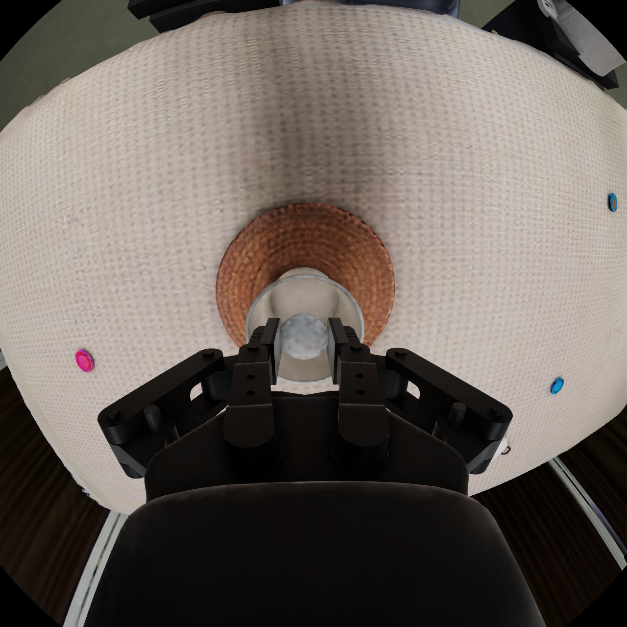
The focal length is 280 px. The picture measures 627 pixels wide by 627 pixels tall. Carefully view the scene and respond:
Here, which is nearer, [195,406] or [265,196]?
[195,406]

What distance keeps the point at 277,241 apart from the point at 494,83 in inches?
11.35

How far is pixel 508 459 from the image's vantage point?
0.355m

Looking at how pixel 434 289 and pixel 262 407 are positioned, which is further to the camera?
pixel 434 289

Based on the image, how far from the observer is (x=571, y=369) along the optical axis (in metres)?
0.299

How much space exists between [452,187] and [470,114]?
0.084 m

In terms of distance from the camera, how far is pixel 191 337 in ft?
0.823

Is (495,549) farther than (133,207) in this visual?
No

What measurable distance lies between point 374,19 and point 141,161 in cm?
26.1

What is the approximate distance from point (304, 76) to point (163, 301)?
0.243m

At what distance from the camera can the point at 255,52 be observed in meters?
0.164

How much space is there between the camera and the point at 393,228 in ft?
0.739

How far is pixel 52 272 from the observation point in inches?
8.56

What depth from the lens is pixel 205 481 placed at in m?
0.051

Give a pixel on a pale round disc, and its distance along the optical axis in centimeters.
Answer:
(304, 329), 15.2 centimeters

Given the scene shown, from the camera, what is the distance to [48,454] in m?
0.415

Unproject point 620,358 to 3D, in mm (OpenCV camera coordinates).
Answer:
(634, 93, 310)

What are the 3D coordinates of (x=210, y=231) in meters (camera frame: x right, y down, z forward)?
(-0.088, -0.070, 0.219)
